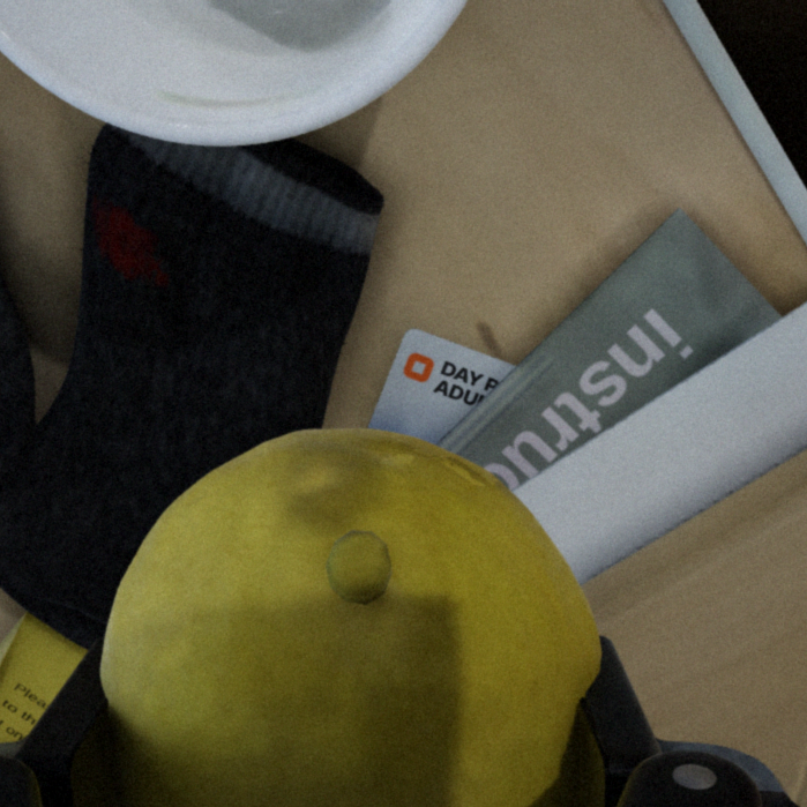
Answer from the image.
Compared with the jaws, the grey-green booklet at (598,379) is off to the right.
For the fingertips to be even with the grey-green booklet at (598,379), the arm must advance 15 cm.
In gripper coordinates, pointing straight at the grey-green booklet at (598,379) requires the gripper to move up.
